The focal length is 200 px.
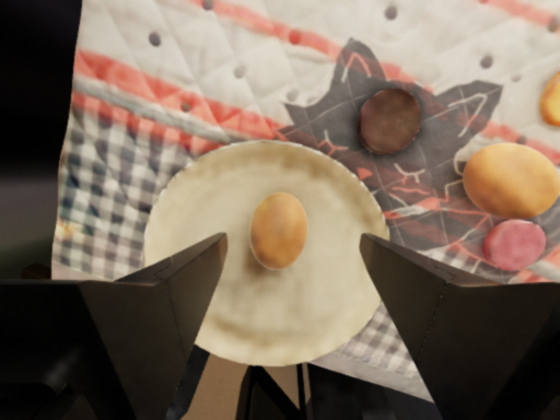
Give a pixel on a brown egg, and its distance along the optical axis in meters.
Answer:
(512, 183), 0.128 meters

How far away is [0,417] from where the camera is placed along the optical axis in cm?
3.4

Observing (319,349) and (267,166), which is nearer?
(267,166)

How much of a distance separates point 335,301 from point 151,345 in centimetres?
16.6

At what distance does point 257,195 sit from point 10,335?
0.137m

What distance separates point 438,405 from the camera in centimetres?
6.4

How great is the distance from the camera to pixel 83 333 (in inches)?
1.58

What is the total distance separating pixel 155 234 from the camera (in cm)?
16.0

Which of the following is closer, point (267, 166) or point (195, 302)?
point (195, 302)

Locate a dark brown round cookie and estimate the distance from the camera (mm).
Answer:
(384,129), 149 mm

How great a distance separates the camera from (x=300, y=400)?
710mm

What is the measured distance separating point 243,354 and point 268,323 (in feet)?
0.112

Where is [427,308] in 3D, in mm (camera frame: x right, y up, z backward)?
(49, -33, -67)

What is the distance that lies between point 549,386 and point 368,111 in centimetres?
15.1

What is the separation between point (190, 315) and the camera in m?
0.074

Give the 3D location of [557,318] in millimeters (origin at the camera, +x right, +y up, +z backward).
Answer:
(54, -21, -39)

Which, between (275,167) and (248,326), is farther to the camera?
(248,326)

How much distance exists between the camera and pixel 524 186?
126mm

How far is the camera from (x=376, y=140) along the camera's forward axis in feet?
0.495

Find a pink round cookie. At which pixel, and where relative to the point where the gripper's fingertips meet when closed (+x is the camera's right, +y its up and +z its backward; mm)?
(522,246), offset (198, -13, -58)
